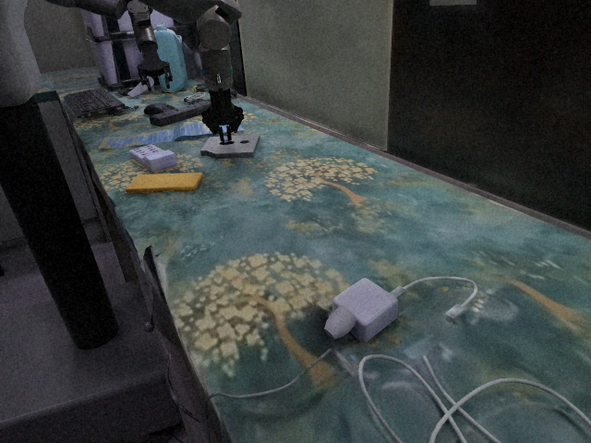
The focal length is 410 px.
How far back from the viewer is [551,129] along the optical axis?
589 millimetres

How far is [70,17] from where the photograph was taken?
2.266 m

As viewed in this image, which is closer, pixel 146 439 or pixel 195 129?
pixel 195 129

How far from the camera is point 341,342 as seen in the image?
0.429 metres

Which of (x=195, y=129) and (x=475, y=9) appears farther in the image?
(x=195, y=129)

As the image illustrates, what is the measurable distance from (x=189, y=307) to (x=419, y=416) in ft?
0.917

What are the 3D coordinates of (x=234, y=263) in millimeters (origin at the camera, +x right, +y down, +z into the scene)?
(-85, 58, 567)

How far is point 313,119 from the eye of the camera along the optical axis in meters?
1.141

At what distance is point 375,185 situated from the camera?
0.755 metres

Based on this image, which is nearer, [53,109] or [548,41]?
[548,41]

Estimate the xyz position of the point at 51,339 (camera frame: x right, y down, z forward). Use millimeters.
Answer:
(-718, 346, 1208)

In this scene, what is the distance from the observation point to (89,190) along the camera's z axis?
2.054 metres

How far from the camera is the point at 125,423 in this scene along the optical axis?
3.595 feet

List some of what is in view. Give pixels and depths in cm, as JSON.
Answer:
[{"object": "blue striped paper sheet", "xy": [150, 138], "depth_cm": 108.3}, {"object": "black keyboard", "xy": [88, 102], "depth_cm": 142.0}, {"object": "white usb charger", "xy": [154, 161], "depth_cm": 87.0}, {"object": "black power strip", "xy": [169, 116], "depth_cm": 119.2}, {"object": "yellow rectangular slab", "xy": [176, 183], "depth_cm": 79.4}, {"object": "white power adapter", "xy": [351, 316], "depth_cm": 41.8}]

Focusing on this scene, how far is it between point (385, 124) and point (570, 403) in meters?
0.664

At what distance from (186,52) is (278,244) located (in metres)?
1.468

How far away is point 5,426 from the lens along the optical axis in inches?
38.60

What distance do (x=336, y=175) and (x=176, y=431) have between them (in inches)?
36.33
